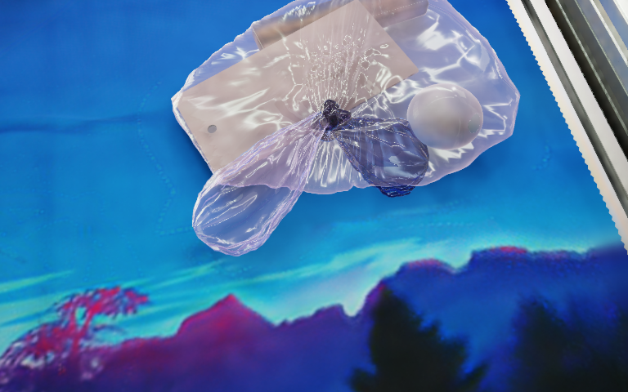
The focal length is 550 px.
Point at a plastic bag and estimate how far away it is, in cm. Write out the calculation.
Pixel: (338, 124)
Opposite edges: (200, 152), (491, 47)
Span in the image = √((491 - 200)² + (152 - 47)²) = 309 px
Physical span ≈ 25.9 cm
Distance = focal length × physical span / span in the image = 550 × 25.9 / 309 = 46.1 cm
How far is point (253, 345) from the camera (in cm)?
41.0
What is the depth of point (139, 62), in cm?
53.3
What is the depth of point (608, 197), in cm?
46.3
